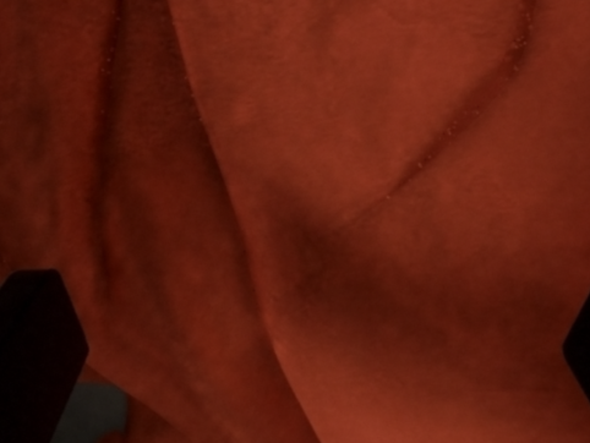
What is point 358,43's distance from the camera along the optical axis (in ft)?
0.398

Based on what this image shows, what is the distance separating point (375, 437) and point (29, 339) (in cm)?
13.7

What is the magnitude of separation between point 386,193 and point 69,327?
0.092 meters

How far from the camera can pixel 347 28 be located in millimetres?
120

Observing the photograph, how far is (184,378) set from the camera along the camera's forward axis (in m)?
0.158

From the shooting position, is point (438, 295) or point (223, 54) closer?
point (223, 54)

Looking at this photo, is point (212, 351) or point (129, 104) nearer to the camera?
point (129, 104)

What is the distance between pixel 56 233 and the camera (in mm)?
137

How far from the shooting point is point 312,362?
16.0 centimetres

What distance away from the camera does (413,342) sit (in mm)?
151

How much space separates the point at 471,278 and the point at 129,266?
10.7 cm

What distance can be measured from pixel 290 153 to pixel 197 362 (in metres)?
0.077

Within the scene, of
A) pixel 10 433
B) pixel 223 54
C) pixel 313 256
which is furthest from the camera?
pixel 313 256

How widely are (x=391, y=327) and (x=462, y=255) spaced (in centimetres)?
3.3

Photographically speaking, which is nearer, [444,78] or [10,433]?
[10,433]

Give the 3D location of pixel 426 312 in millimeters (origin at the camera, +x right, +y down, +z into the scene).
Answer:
(42, 29, 147)

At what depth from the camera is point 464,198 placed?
0.454 ft

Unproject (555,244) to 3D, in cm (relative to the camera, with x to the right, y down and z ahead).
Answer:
(7.7, 0.7, 13.7)

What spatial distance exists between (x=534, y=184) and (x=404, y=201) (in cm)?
3.8

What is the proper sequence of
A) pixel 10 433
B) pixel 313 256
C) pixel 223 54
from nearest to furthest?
pixel 10 433
pixel 223 54
pixel 313 256

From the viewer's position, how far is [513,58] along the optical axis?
0.418 feet

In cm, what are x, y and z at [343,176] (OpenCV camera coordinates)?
(1.4, -1.3, 13.3)

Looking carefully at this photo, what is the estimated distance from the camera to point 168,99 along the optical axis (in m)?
0.137
